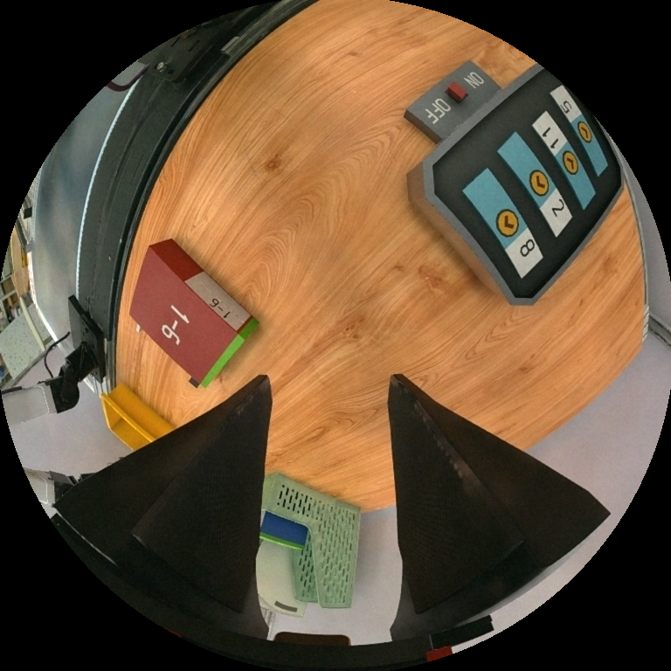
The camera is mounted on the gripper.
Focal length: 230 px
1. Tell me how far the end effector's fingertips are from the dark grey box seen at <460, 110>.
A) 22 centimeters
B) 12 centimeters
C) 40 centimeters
A
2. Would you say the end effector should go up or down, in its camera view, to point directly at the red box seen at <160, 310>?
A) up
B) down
A
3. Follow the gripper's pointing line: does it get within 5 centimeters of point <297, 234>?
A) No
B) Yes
A
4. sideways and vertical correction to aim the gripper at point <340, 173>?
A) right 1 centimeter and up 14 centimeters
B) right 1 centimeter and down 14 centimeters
A
